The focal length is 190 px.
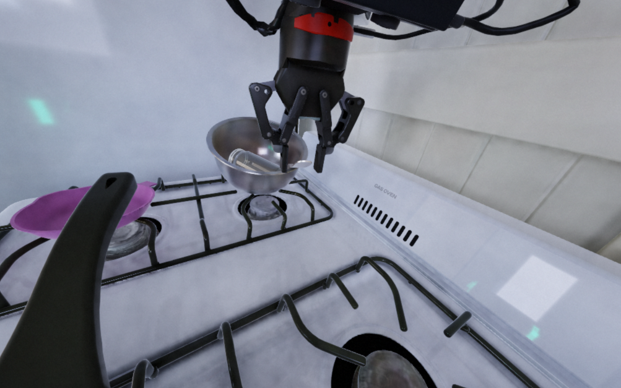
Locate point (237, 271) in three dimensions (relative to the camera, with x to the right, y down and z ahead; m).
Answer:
(-0.093, 0.098, 0.241)

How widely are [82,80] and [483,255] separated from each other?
0.679 meters

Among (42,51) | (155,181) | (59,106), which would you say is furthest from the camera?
(155,181)

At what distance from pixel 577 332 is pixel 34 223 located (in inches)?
22.37

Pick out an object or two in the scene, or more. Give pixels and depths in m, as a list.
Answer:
- stove grate (135, 375): 0.129 m
- black frying pan (68, 335): 0.102 m

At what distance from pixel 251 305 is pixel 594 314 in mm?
309

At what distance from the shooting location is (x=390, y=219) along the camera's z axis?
1.027 ft

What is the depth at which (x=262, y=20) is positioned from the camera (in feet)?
1.418

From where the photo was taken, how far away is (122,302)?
194mm

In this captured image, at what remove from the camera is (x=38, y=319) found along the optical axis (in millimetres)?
102

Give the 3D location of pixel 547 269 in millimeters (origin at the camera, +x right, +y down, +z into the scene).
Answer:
(228, 73, 188)

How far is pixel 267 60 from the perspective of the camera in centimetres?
47.3

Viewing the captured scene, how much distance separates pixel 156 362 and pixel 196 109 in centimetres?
46.6

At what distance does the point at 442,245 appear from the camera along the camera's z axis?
0.255 metres

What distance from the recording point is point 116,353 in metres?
0.159

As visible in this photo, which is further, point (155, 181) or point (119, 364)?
point (155, 181)

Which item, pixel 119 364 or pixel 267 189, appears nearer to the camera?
pixel 119 364

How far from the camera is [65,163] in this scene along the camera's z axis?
0.376 meters
